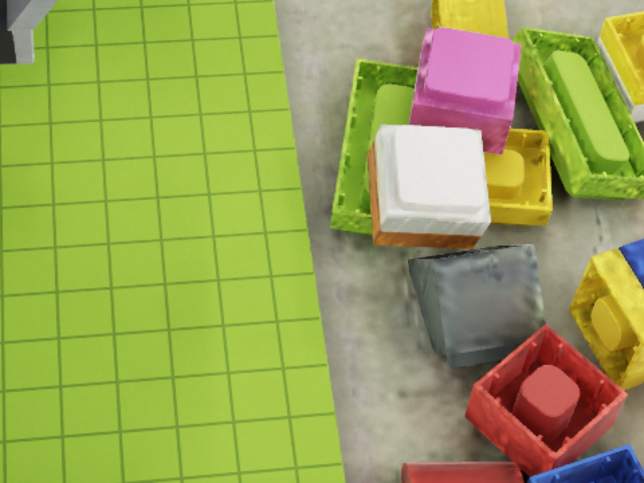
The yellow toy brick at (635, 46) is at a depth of 20 in.
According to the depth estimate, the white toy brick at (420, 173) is 17 in from the camera.
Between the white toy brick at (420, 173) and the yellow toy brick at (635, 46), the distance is 5 in.
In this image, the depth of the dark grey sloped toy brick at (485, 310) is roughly 17 in.
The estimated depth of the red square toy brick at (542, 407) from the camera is 16 in.
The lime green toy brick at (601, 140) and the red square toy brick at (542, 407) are 4 in apart.
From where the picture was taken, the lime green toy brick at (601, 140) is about 19 in away.
